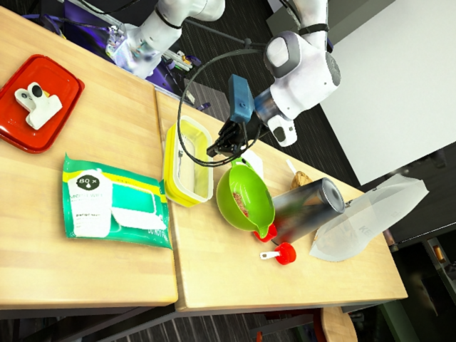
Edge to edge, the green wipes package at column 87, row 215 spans 14.3cm.
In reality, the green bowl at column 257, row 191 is 18.6cm wide.
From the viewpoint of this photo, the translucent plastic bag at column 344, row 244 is 123.5cm away.
